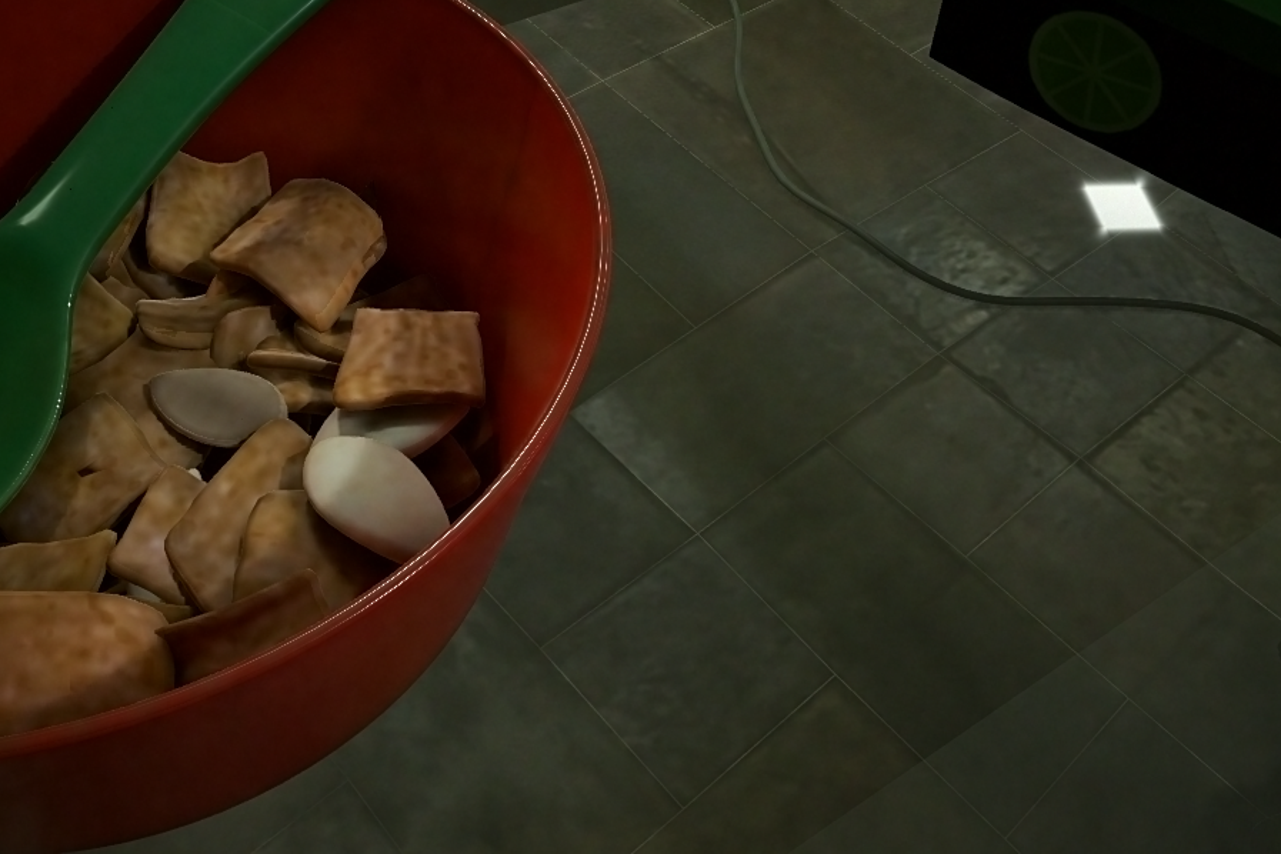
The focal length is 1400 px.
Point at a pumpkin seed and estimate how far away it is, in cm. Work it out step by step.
Pixel: (396, 501)
Opposite edges: (338, 529), (408, 460)
Size in pixels = sqrt((408 - 338)^2 + (529 - 460)^2) = 98 px
Actual size: about 1.2 cm
Distance from the camera = focal length * actual size / size in pixels = 1400 * 1.2 / 98 = 17.1 cm
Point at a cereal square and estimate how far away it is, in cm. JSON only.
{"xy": [310, 227], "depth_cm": 18.4}
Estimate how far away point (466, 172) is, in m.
0.186
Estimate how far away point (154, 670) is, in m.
0.143
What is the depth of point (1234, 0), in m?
0.219
